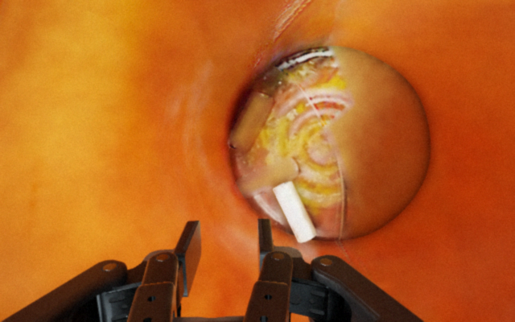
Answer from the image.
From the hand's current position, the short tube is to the right.
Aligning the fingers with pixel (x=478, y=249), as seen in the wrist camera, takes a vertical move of 14 millimetres down.
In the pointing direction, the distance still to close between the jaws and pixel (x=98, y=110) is 14 millimetres.
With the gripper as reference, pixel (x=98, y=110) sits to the left.
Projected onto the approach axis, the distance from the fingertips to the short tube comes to 120 millimetres.
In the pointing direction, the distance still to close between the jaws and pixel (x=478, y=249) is 5 millimetres.
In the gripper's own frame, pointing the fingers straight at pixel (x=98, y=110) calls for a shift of 73 millimetres left and 70 millimetres up.
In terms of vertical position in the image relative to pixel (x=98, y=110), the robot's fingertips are further down.
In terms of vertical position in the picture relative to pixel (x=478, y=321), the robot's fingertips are further up.
